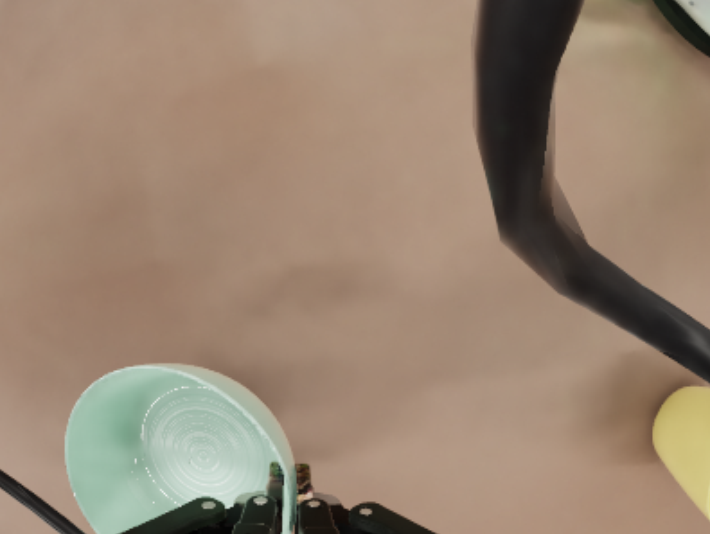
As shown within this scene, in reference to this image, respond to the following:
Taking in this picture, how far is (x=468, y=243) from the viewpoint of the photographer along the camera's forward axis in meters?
0.26

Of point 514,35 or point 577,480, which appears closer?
point 514,35

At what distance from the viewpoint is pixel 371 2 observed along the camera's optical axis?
0.26m

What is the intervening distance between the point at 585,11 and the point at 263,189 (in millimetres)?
253

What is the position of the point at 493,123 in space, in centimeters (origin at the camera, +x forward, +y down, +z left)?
(2.4, -0.8, -0.8)

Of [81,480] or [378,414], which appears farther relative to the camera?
[378,414]

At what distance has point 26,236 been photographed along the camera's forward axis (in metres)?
0.28

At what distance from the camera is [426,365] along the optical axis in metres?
0.26

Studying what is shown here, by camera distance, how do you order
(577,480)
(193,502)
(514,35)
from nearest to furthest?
(514,35), (193,502), (577,480)

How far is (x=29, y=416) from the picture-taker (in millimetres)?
286

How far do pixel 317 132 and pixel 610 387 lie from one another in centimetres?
24.6

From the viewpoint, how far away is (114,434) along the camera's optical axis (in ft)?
0.68

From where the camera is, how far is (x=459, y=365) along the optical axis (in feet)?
0.85

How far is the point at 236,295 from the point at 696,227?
31.1 centimetres

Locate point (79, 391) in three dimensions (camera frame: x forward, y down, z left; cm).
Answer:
(28.0, 9.3, 20.2)

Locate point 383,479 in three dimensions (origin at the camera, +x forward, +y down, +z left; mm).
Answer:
(264, 134, -21)

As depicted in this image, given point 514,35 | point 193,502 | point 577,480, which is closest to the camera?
point 514,35

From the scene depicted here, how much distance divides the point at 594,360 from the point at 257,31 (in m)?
0.30

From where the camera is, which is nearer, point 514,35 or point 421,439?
point 514,35

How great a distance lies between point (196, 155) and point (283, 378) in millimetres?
152

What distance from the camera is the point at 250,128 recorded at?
0.27m

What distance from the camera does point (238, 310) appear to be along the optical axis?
10.61 inches

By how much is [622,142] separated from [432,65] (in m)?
0.13
